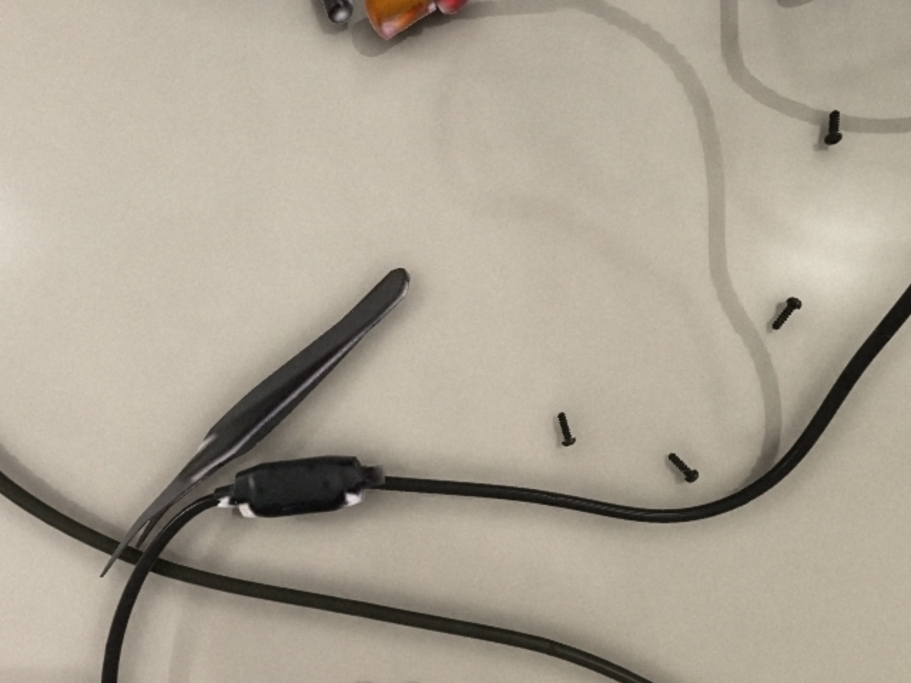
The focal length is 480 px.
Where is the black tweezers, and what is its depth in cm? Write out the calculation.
Position in the image: (365, 312)
Endpoints: (124, 537), (409, 274)
Apparent size = sqrt((409 - 124)^2 + (537 - 274)^2) = 388 px
Real size ≈ 9.8 cm
Depth = focal length * real size / apparent size = 480 * 9.8 / 388 = 12.1 cm
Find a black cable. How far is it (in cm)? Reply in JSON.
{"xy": [274, 495], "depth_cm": 12.1}
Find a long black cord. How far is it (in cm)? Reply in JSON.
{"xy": [511, 635], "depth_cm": 12.9}
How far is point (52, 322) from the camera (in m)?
0.131
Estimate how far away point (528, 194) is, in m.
0.128
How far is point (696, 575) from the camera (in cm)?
13.2
